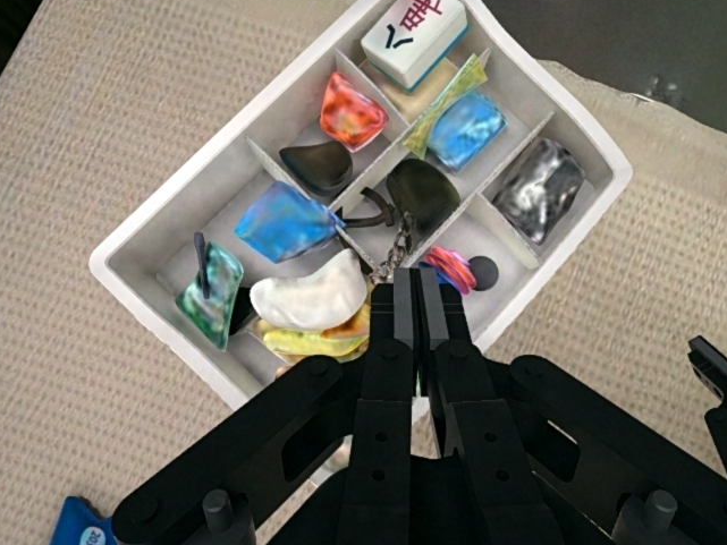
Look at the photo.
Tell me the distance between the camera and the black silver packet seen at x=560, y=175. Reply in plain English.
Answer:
Roughly 28.3 centimeters.
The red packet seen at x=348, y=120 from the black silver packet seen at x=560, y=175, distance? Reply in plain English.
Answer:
~11.4 centimeters
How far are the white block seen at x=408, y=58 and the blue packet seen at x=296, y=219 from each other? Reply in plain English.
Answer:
Estimated: 8.8 centimeters.
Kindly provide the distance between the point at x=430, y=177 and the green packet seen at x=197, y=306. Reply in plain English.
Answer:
Somewhere around 12.1 centimeters.
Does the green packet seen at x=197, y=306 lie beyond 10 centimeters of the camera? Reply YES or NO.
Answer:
YES
